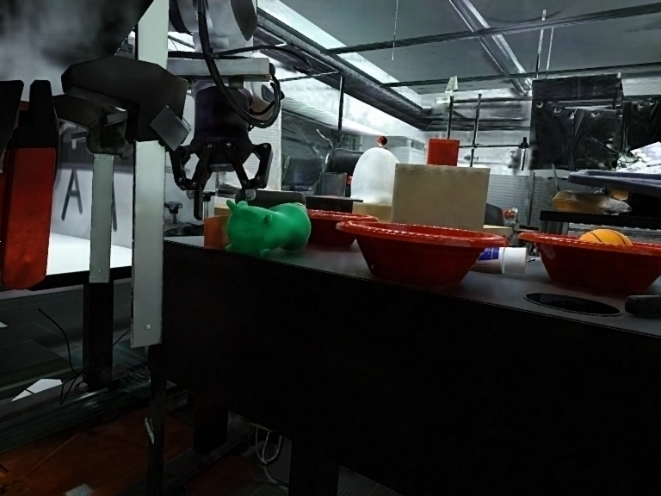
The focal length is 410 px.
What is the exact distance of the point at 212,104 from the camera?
21.71 inches

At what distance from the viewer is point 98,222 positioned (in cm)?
42.0

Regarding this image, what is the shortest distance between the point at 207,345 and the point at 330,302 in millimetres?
207

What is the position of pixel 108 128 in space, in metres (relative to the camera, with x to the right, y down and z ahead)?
(-0.217, -0.116, 0.405)

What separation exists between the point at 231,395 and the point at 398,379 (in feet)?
0.779

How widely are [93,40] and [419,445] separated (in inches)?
16.32

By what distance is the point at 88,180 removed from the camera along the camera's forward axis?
1116mm

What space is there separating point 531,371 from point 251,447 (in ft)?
3.983

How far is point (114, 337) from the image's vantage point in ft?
7.146

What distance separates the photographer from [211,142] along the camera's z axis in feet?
1.847

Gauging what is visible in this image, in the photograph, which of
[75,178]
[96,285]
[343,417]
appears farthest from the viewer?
[96,285]

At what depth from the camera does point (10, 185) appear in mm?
210

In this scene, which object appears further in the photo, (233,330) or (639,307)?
(233,330)

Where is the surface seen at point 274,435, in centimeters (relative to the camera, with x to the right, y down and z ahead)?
(-18.4, 61.1, 135.3)

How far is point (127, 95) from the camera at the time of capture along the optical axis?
237 millimetres

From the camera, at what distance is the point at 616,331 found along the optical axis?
296mm

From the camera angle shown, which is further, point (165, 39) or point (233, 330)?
point (233, 330)
